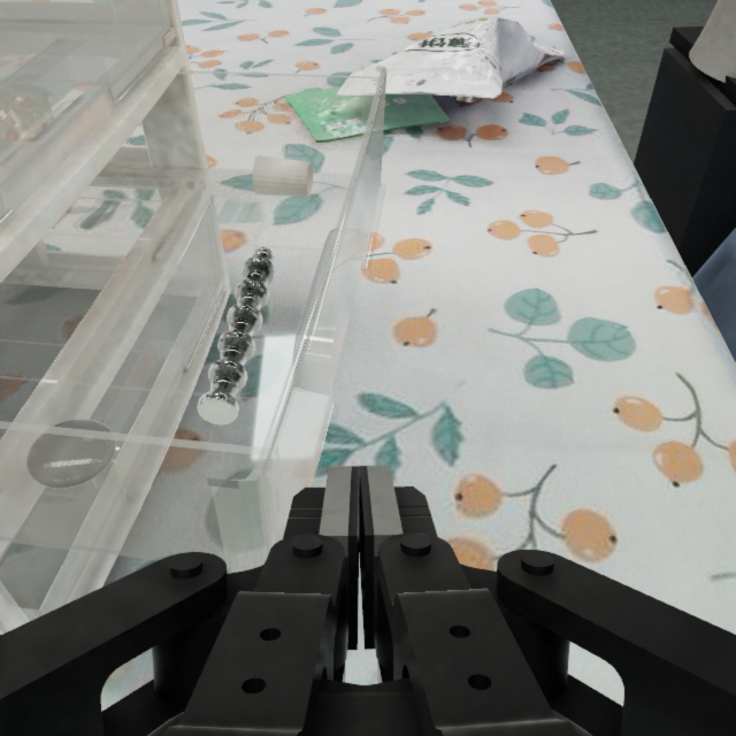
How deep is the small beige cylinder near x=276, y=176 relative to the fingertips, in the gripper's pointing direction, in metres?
0.161 m or so.
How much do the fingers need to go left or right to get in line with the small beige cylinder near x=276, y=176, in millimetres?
Roughly 33 mm left for the small beige cylinder near x=276, y=176.
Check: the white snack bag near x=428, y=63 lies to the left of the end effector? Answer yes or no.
no
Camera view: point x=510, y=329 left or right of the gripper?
Right, judging by the image.
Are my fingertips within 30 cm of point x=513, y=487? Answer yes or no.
yes
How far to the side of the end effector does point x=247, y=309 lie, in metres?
Looks like 0.035 m left.
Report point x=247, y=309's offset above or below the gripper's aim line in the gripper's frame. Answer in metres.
In the gripper's own frame, the vertical correction needed to align with point x=247, y=309 is 0.034 m up.
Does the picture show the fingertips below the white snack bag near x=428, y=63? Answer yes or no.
Yes.
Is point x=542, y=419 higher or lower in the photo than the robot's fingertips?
In the photo, point x=542, y=419 appears higher than the robot's fingertips.
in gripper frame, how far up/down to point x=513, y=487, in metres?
The TCP, moving up or down in gripper coordinates to center on point x=513, y=487, needs to go 0.042 m down.
